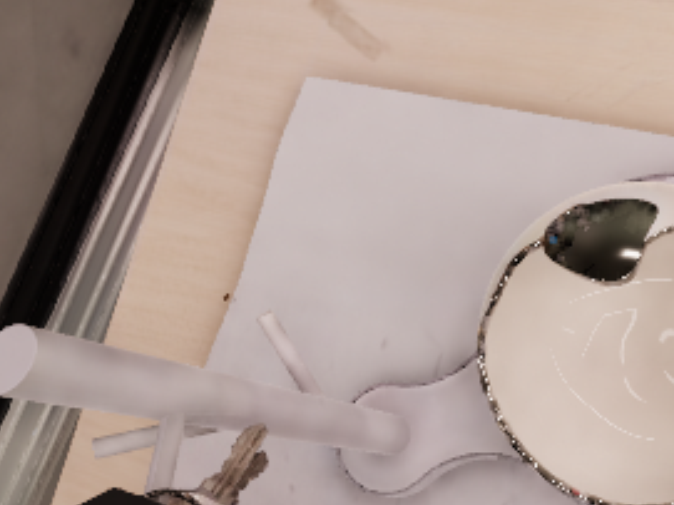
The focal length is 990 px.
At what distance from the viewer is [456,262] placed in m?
0.51

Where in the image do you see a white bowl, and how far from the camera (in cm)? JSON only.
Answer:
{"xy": [662, 349], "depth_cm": 43.4}

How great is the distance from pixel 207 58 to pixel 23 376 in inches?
15.48

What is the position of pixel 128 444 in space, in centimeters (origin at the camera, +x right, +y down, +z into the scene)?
(-7.5, 7.1, 37.9)

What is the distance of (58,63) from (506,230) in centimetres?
113.4

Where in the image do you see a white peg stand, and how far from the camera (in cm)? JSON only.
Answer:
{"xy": [23, 364], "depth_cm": 27.9}

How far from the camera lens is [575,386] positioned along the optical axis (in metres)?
0.44

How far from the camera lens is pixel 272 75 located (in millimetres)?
616

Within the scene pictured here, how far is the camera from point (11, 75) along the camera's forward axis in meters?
1.54

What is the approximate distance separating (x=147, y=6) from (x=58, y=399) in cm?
118.3

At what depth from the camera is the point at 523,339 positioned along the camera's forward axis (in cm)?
44.1

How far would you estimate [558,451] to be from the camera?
421 millimetres

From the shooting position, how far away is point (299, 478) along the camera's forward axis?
0.52 m

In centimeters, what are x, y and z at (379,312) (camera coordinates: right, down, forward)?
(2.3, 3.1, 52.4)

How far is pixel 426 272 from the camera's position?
517 millimetres
